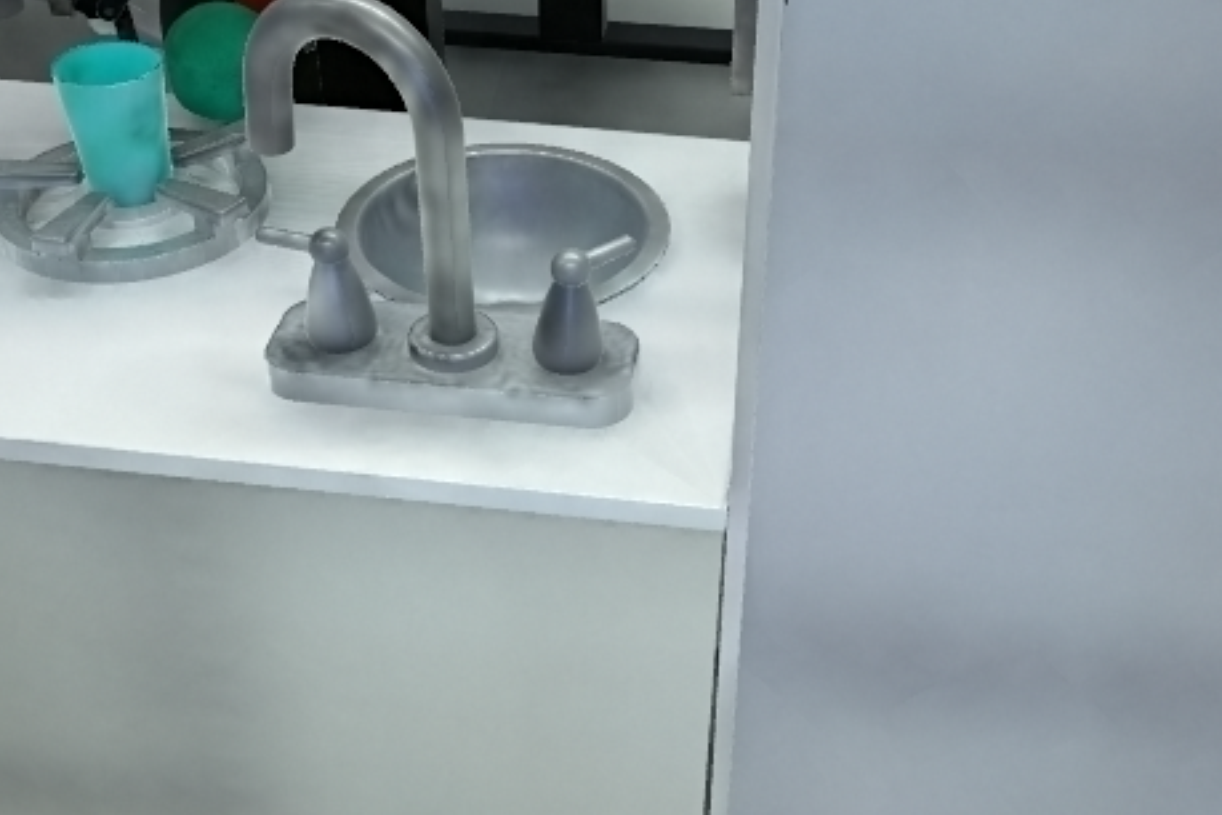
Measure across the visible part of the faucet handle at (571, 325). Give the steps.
Physical size ≈ 5.5 cm
Opposite edges: (558, 372), (594, 247)
Size in the image = sqrt((594 - 558)^2 + (372 - 247)^2) = 130 px
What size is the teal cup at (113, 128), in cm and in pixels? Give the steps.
Physical size ≈ 8.0 cm
Opposite edges: (103, 43), (124, 207)
Size in the image = sqrt((124 - 103)^2 + (207 - 43)^2) = 165 px
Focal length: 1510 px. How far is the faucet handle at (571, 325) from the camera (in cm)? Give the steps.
Depth = focal length * physical size / size in the image = 1510 * 5.5 / 130 = 63.9 cm
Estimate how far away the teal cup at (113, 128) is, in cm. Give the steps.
Depth = focal length * physical size / size in the image = 1510 * 8.0 / 165 = 73.2 cm
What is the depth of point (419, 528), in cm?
62.8
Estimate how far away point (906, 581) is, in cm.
62.4
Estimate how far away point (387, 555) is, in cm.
63.9
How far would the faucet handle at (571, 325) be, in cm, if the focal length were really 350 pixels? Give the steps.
Depth = focal length * physical size / size in the image = 350 * 5.5 / 130 = 14.8 cm
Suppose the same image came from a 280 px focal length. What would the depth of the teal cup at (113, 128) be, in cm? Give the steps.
Depth = focal length * physical size / size in the image = 280 * 8.0 / 165 = 13.6 cm
